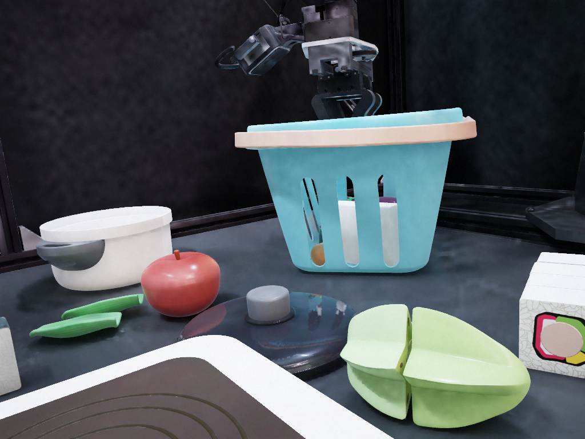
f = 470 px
> Estimate how far from the lens the white sushi slice at [547, 282] is.
[a] 45.1 centimeters [b] 25.0 centimeters
[b]
> Judging from the image, how far is the red toy fruit at [188, 275] from the light blue basket at [348, 144]?
[a] 64.7 centimeters [b] 30.1 centimeters [c] 14.0 centimeters [d] 139.0 centimeters
[c]
> Estimate how far from the lens the red toy fruit at [188, 275] is.
[a] 32.1 centimeters [b] 17.0 centimeters [c] 60.8 centimeters
[a]
> Tell me which of the green toy vegetable at [99, 322] and the white round container at [92, 238] sits nearer to the lens.
[a] the green toy vegetable [b] the white round container
[a]
> Let me know the depth of the light blue basket at [348, 144].
[a] 48.8 centimeters [b] 32.4 centimeters
[b]
> Which is at less depth: pixel [71, 124] or pixel [229, 190]?
[a] pixel [229, 190] [b] pixel [71, 124]
[b]
